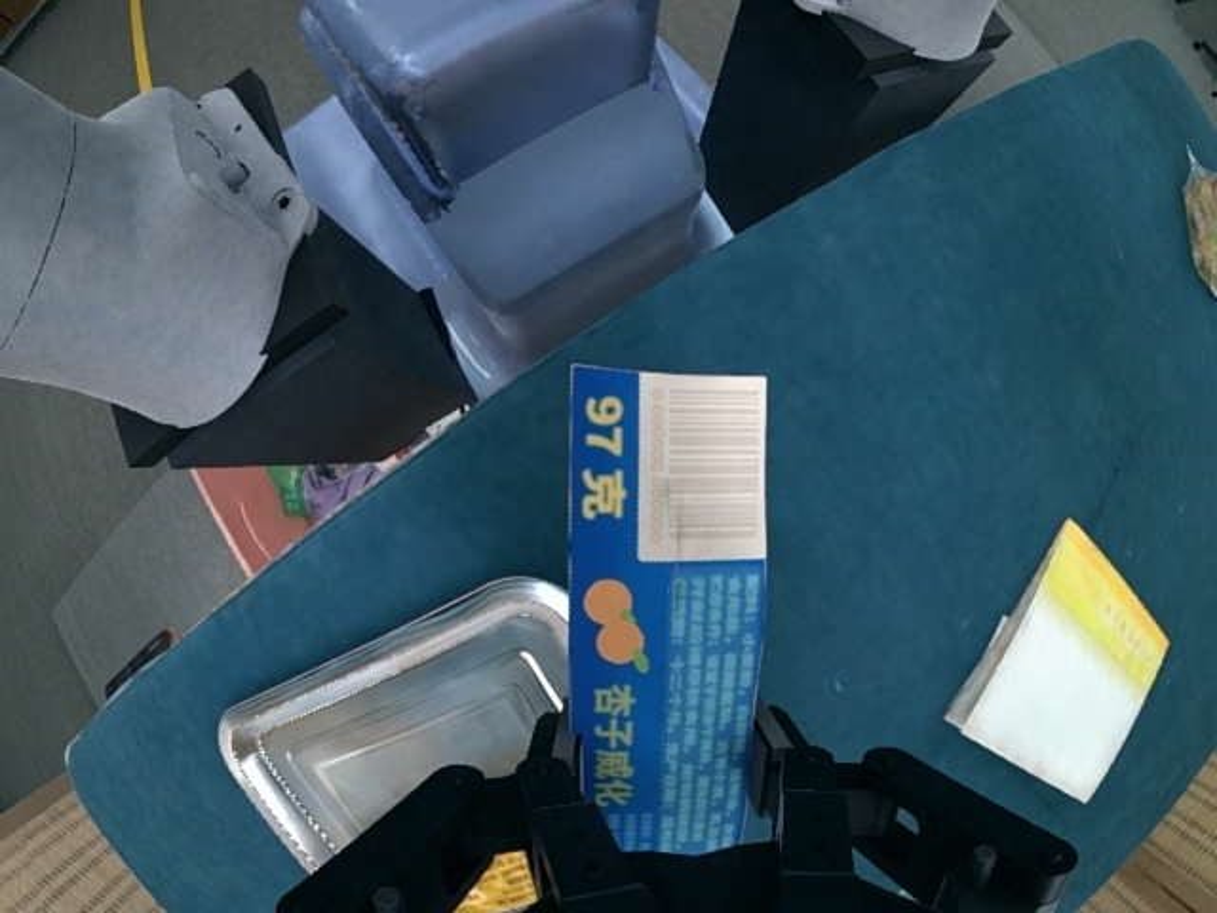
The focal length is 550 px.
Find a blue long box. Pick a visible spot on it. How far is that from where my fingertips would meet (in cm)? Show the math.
Where the fingertips would meet: pixel (661, 731), depth ≈ 14.6 cm
Blue long box: pixel (639, 683), depth ≈ 12.5 cm
Ahead = object depth - fingertip depth = 12.5 - 14.6 = -2.1 cm
Right of the fingertips ≈ -0.8 cm
Down from the fingertips ≈ -2.5 cm
Straight-line distance = √(ahead² + right² + down²) = √((-2.1)² + (-0.8)² + (-2.5)²) = 3.4 cm
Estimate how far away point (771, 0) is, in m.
0.288
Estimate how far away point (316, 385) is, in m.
0.294
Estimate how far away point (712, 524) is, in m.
0.125
